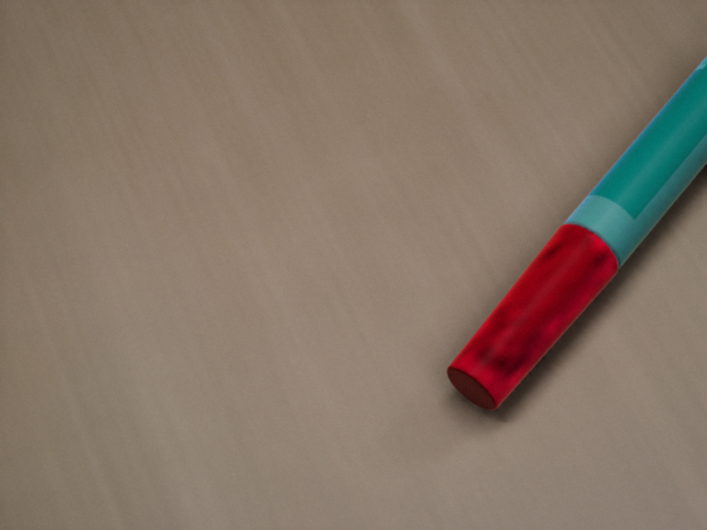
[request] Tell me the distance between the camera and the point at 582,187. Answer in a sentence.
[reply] The point at 582,187 sits about 402 mm away.
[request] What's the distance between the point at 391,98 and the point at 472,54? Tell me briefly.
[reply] roughly 24 mm
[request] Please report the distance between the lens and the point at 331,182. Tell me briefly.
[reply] 411 mm.
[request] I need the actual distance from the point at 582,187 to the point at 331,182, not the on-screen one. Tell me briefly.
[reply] Somewhere around 60 mm.
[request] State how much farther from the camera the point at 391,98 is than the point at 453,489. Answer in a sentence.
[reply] The point at 391,98 sits 55 mm further back.
